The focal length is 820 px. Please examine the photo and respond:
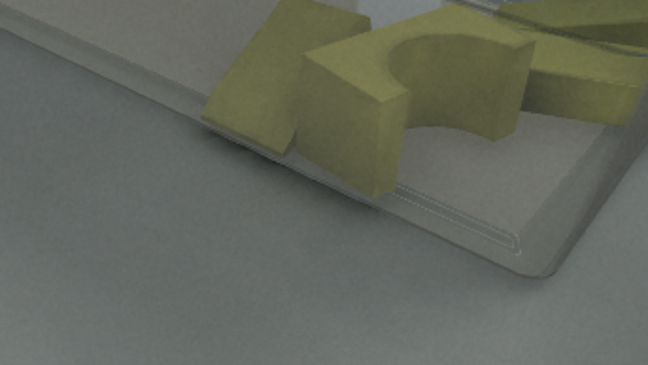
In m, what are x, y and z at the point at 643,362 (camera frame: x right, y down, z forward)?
(0.068, 0.038, 0.181)

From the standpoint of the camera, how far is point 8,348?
0.17 meters

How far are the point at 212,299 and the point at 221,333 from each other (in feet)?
0.03

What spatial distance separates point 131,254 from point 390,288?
0.06 meters

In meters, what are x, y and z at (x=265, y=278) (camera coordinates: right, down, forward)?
(-0.014, 0.022, 0.192)

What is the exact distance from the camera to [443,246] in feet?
0.68

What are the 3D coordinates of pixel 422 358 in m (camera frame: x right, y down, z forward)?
(0.021, 0.037, 0.177)

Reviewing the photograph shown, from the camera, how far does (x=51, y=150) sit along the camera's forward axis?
8.92 inches

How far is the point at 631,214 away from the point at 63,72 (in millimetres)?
177

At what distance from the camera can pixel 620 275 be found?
20.3cm

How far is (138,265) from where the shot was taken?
192 millimetres

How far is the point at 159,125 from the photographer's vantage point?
0.24 metres

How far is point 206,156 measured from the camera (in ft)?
0.76

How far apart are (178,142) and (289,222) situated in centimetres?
4.7

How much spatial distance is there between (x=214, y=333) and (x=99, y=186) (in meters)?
0.06

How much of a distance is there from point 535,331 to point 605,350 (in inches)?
0.59

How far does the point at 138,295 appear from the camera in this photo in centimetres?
18.4

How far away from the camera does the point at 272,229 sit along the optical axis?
8.13 inches
